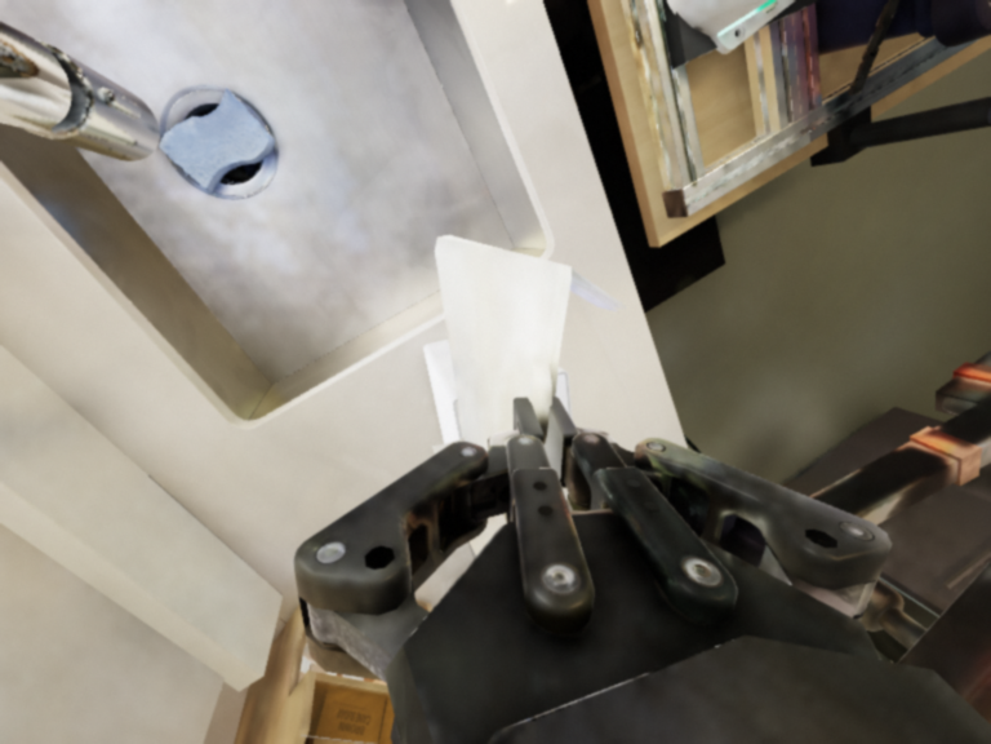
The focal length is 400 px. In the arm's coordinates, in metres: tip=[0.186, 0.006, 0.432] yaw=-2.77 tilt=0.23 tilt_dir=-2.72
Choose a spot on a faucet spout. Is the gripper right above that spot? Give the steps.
Faucet spout: at (89, 109)
Going straight down, the gripper lands at: (415, 291)
Error right in the image ≈ -0.151 m
Error up in the image ≈ 0.113 m
Image right, in the arm's axes = (cos(yaw), sin(yaw)) = (cos(-2.77), sin(-2.77)) = (-0.932, -0.363)
Image up, in the arm's axes = (-sin(yaw), cos(yaw)) = (0.363, -0.932)
Move = error right × image right + error up × image up = -0.151 × (-0.932, -0.363) + 0.113 × (0.363, -0.932) = (0.182, -0.051) m
New position = tip + move = (0.186, 0.006) + (0.182, -0.051) = (0.368, -0.045) m
Distance to move = √(0.182² + (-0.051)²) = 0.189 m
Lined up (within 0.02 m)? 0.189 ≥ 0.02, so no
